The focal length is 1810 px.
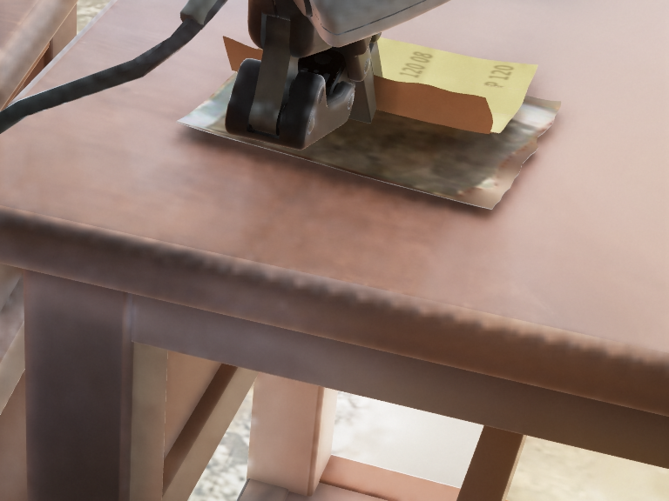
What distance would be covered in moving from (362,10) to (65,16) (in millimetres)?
366

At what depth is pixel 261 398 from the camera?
1098mm

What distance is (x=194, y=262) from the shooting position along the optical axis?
0.62 meters

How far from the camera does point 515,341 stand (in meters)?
0.60

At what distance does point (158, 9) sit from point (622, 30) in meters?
0.20

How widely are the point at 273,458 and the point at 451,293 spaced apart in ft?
1.74

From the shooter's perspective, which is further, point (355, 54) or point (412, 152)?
point (412, 152)

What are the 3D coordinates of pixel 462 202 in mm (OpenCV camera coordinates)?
(47, -18, 655)

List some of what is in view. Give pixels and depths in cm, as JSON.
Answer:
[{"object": "yellow sandpaper sheet", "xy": [457, 90], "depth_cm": 72.2}]

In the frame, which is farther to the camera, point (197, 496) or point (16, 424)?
point (197, 496)

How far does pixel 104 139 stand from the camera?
682mm

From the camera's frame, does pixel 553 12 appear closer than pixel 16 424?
Yes

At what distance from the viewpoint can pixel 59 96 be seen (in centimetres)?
48.1

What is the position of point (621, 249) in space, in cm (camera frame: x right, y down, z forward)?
(10.2, 0.0, 64.1)

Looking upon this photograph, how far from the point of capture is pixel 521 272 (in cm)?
62.3

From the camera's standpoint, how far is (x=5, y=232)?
63.5cm

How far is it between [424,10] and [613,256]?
0.20 meters

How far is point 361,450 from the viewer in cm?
128.3
